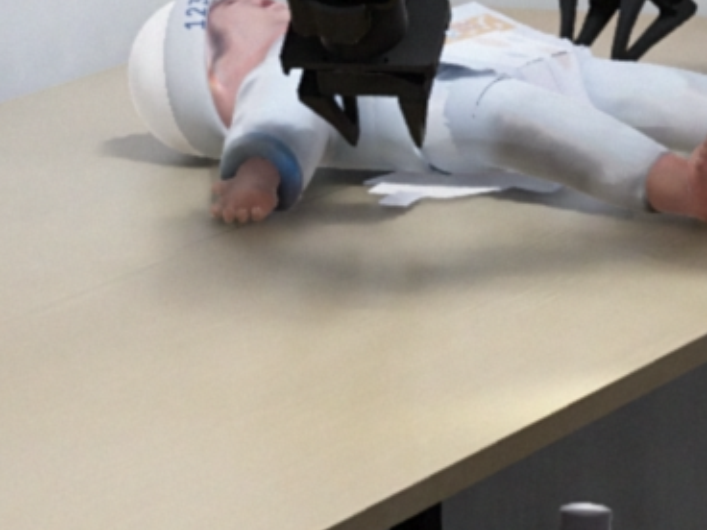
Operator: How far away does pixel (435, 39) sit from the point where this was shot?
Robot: From the lens, pixel (435, 39) is about 11.3 feet away.
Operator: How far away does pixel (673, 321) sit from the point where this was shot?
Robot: From the lens, pixel (673, 321) is about 10.4 feet away.
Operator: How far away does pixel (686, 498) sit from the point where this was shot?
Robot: From the lens, pixel (686, 498) is about 14.7 feet away.
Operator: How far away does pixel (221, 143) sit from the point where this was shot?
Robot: From the lens, pixel (221, 143) is about 12.2 feet away.
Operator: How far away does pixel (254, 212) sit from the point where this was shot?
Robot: From the lens, pixel (254, 212) is about 11.5 feet away.
